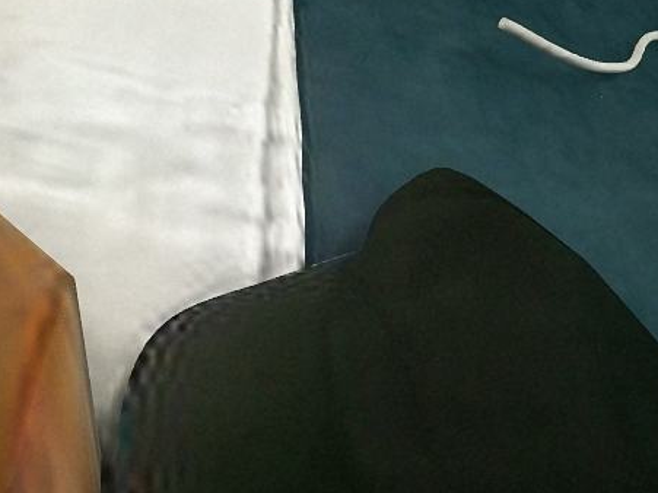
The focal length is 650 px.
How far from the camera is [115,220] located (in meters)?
0.249

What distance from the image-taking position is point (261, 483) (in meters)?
0.198

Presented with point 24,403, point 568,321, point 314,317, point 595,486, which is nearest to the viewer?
point 24,403

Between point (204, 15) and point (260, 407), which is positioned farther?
point (204, 15)

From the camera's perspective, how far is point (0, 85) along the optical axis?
0.842ft

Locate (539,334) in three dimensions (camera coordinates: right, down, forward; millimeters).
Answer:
(67, 28, 212)

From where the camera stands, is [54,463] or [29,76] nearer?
[54,463]

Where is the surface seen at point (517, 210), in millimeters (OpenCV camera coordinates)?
(71, -14, 252)

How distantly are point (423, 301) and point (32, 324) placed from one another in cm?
12.6

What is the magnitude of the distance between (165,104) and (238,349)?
0.126 meters

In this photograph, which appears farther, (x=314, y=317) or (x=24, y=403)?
(x=314, y=317)

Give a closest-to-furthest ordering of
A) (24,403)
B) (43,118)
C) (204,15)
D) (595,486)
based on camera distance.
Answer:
1. (24,403)
2. (595,486)
3. (43,118)
4. (204,15)

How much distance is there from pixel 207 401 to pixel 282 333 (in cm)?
3.7

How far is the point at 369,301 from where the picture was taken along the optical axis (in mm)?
241

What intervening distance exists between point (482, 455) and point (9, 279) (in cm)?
14.7

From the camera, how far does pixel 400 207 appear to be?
25.9 cm

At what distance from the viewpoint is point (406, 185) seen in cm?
27.3

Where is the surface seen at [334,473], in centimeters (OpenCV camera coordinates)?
(0.2, 7.0, 20.2)

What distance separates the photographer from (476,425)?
204mm

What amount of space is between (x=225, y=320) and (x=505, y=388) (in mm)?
97

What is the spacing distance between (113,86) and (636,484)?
0.807 feet

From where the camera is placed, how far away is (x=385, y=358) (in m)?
0.223

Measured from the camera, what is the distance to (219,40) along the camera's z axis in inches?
12.58
